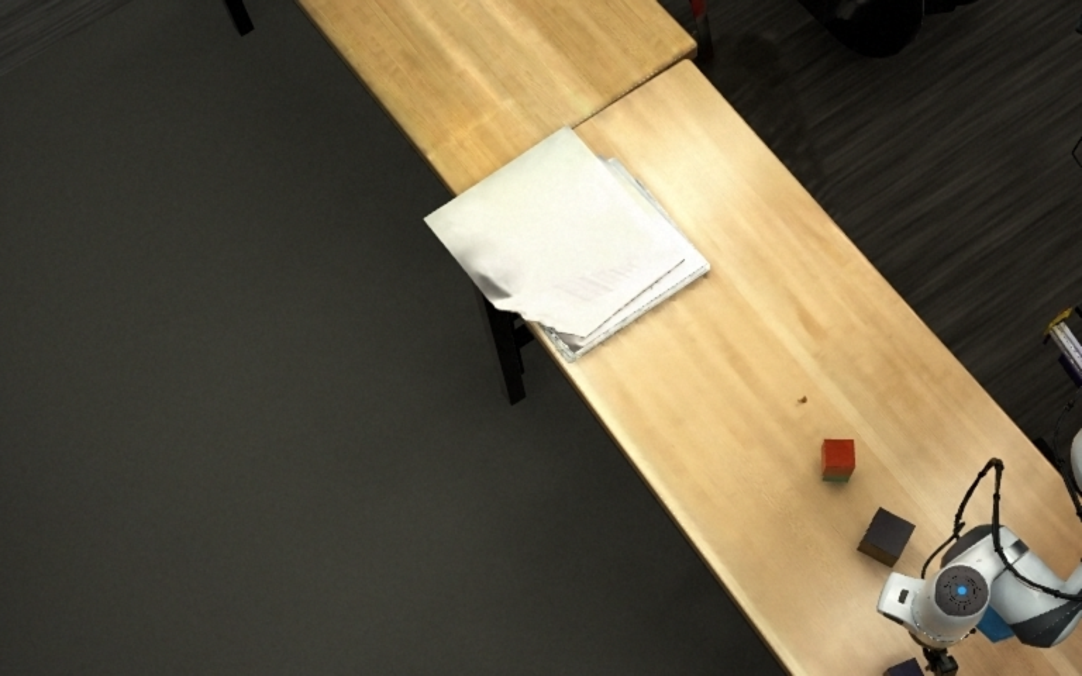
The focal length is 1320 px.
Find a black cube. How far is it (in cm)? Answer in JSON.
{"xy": [882, 528], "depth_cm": 221.6}
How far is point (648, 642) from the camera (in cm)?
323.0
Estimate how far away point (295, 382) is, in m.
3.586
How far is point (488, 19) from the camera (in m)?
2.772
